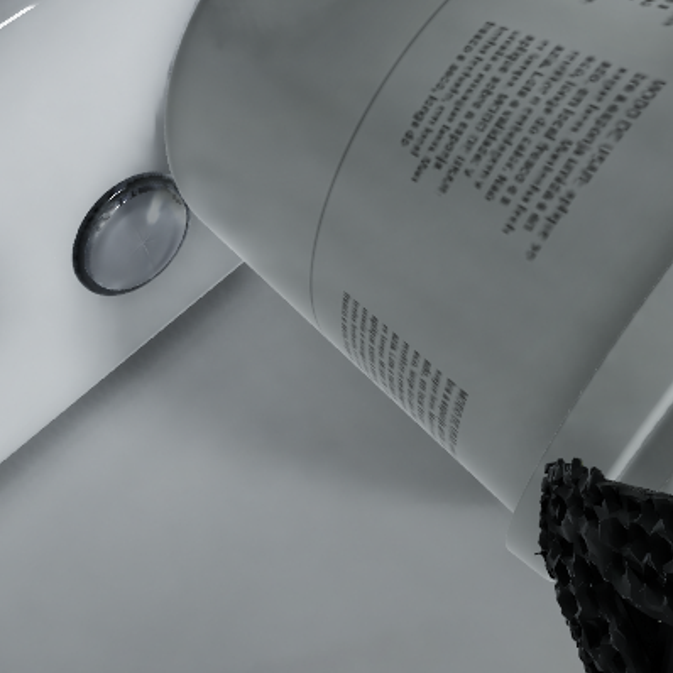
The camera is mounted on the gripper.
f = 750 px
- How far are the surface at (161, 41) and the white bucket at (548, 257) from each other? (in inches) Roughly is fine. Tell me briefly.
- About 5 in.
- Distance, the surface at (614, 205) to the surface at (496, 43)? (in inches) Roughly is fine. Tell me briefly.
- Somewhere around 2 in.
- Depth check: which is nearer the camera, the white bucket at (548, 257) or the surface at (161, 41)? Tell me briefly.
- The white bucket at (548, 257).
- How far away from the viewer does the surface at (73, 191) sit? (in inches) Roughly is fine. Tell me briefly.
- I'd say 9 in.
